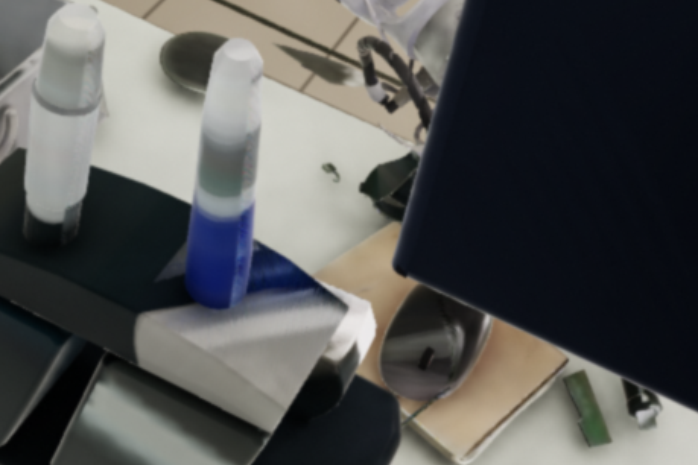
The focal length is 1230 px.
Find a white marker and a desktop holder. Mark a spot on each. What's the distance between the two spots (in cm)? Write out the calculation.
White marker: at (47, 146), depth ≈ 38.4 cm
Desktop holder: at (236, 357), depth ≈ 41.9 cm
Gap across the image ≈ 8.6 cm
Depth gap = 41.9 - 38.4 = 3.5 cm
Straight-line distance = sqrt(gap across the image^2 + depth gap^2) = sqrt(8.6^2 + 3.5^2) = 9.3 cm
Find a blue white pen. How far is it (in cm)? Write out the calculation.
Pixel: (231, 160)
Opposite edges: (196, 171), (256, 176)
Size in pixels = sqrt((256 - 196)^2 + (176 - 171)^2) = 60 px
Physical size ≈ 1.8 cm
Depth = focal length * physical size / size in pixels = 1230 * 1.8 / 60 = 36.9 cm
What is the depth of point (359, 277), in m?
0.806
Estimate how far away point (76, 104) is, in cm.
37.1
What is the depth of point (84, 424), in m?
0.469
